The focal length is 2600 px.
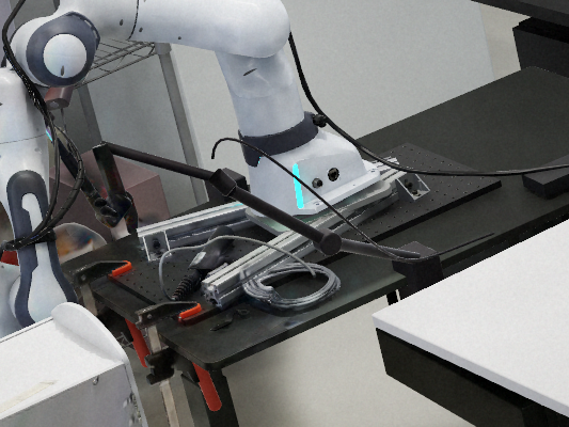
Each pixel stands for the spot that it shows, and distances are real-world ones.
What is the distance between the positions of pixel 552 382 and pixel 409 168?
2.598 feet

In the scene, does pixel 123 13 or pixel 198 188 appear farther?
pixel 198 188

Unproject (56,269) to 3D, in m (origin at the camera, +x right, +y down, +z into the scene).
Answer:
(-0.356, 0.087, 4.054)

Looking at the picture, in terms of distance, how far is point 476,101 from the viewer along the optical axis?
15.612 feet

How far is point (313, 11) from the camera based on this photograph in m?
5.810

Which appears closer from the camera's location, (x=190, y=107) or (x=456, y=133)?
(x=456, y=133)

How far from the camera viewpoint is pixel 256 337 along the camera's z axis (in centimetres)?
403.7

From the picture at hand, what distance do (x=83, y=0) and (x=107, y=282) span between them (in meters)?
0.534

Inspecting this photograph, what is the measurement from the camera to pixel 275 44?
4127mm

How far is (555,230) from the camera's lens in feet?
13.334

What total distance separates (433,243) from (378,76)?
1769mm

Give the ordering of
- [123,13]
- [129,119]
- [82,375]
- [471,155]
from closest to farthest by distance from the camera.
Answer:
[82,375]
[123,13]
[471,155]
[129,119]

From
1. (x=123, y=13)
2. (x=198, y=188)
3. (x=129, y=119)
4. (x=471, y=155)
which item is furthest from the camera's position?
(x=129, y=119)

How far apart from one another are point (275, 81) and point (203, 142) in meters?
1.513

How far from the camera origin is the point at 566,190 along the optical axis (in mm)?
4286

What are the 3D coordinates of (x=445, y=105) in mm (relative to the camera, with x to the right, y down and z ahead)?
(297, -199, 4780)

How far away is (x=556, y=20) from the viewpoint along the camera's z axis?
5.042 metres

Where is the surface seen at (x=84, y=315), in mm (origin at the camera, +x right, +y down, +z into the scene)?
(-294, 150, 3828)

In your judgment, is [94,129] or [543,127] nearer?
[543,127]

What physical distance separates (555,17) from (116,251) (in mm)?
1078

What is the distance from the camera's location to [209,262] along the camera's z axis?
4.274 metres

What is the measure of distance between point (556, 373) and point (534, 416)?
77.0cm

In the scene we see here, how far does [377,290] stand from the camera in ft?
13.449
